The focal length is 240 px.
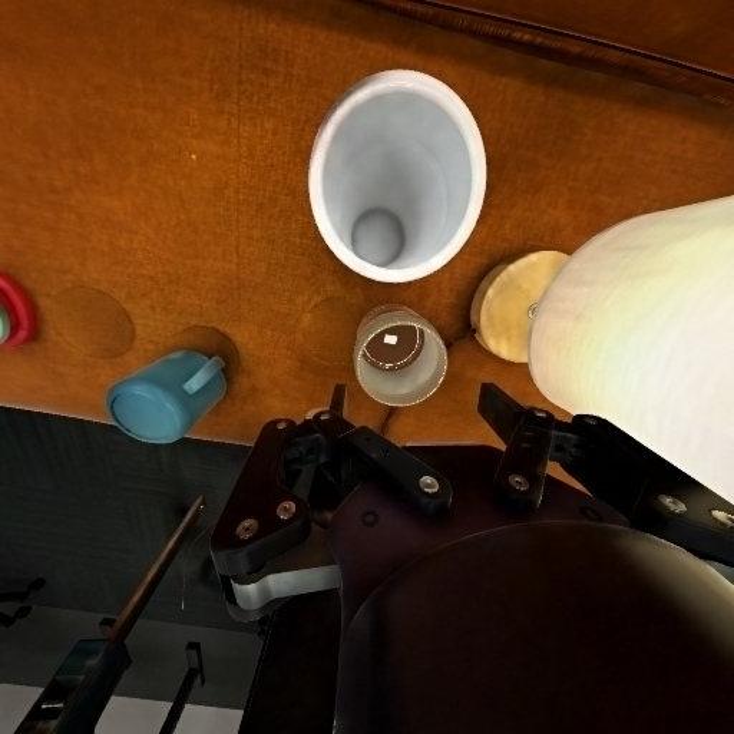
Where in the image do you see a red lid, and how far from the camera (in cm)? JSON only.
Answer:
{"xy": [10, 301], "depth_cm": 27.7}

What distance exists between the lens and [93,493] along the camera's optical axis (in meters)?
1.065

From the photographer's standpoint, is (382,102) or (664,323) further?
(382,102)

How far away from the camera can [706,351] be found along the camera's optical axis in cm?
8.3

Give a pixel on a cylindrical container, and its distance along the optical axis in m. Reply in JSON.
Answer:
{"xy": [406, 340], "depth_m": 0.302}

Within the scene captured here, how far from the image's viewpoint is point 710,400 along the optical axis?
0.082m

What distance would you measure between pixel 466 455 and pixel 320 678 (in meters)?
0.339

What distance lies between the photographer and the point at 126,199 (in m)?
0.256

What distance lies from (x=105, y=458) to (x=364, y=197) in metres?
1.410

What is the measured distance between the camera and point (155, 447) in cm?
95.9

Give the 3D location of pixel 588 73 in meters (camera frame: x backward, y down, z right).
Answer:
(-0.238, -0.288, 0.217)

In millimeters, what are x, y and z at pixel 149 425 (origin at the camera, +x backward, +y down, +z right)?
(-258, 62, -231)

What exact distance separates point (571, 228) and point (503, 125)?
0.417 ft

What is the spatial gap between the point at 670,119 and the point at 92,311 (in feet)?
2.180

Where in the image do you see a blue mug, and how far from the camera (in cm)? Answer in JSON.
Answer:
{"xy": [164, 396], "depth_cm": 24.3}

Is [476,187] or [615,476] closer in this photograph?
[615,476]

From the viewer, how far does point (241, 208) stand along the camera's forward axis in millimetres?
257

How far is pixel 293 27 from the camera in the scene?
8.66 inches

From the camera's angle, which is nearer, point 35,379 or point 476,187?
point 476,187

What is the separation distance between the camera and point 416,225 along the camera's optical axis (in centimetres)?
21.6
